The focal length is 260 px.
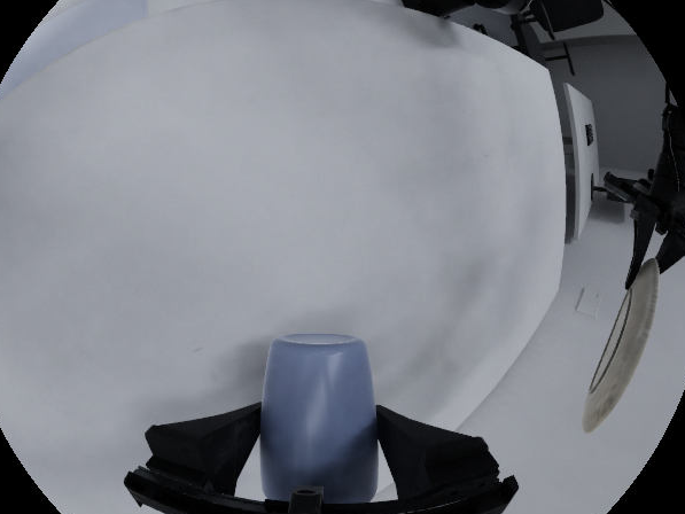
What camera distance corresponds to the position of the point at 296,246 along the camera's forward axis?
0.644 ft

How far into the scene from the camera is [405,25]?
0.200 meters

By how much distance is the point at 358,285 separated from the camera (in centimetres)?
23.5

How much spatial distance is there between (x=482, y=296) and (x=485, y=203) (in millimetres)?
148

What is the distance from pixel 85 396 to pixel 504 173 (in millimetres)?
585

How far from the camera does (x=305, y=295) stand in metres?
0.209

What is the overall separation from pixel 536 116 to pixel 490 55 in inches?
8.86

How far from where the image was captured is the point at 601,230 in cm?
96.9

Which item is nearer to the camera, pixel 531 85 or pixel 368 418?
pixel 368 418

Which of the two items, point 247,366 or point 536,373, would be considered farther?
point 536,373

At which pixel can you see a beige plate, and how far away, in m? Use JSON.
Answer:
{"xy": [594, 388], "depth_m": 0.141}

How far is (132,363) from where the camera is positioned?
0.142 meters

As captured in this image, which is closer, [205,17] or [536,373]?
[205,17]

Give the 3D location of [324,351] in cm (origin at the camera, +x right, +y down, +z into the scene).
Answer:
(-0.9, 4.5, 11.8)

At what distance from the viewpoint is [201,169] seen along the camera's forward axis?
0.486 feet

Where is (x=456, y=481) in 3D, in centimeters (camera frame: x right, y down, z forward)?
(4.3, 8.2, 6.3)

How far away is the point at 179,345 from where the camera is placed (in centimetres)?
16.2

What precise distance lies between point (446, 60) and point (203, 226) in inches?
12.91
